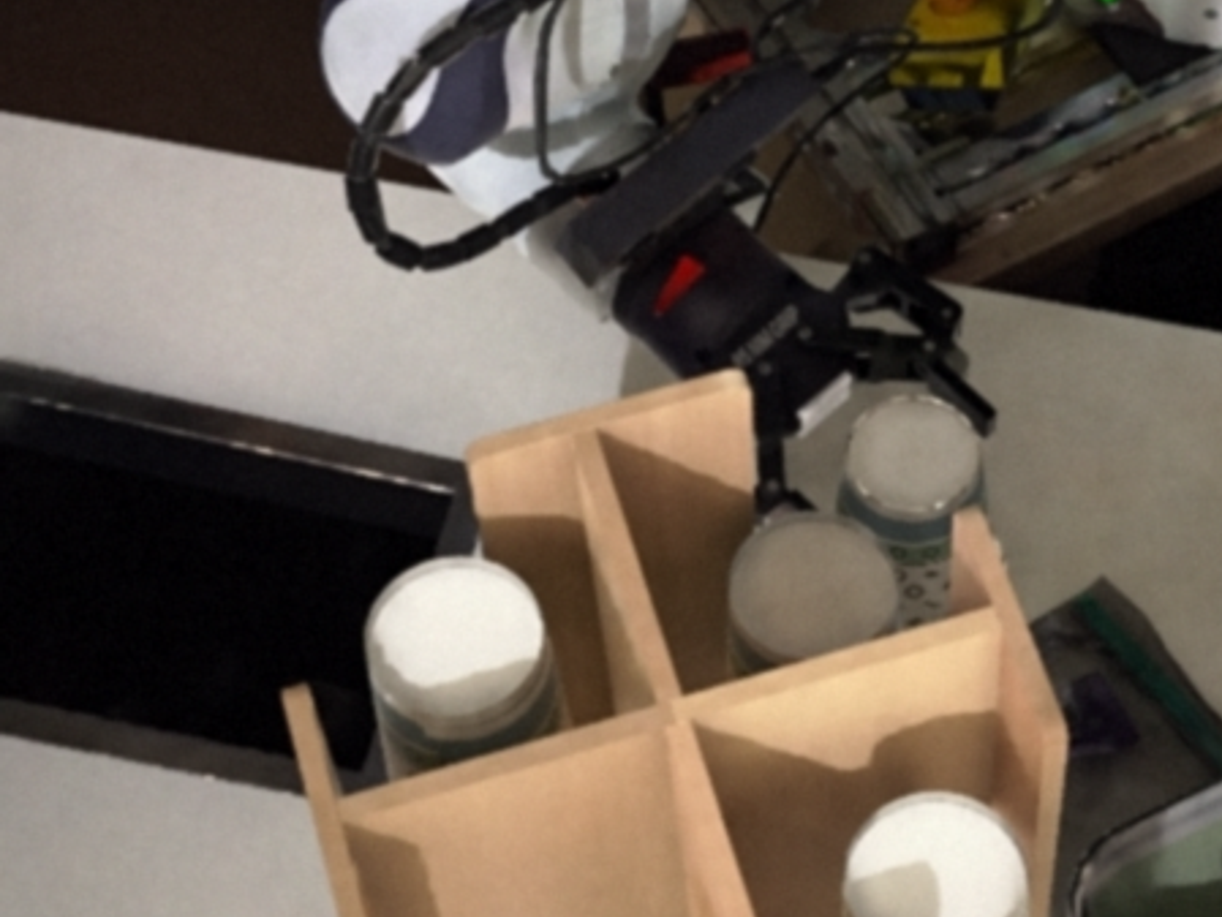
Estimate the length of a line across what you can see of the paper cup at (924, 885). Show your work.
True size ~ 5.6 cm
Opposite edges: (843, 885), (1026, 885)
Size in pixels = 1026 - 843 = 183 px
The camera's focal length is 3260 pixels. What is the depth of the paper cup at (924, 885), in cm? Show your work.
Distance from the camera = focal length * true size / size in pixels = 3260 * 5.6 / 183 = 99.8 cm
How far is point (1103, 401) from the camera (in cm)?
160.0
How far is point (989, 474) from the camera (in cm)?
157.8
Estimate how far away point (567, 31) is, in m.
1.431
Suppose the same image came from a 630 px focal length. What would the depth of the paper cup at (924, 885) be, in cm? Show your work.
Distance from the camera = focal length * true size / size in pixels = 630 * 5.6 / 183 = 19.3 cm
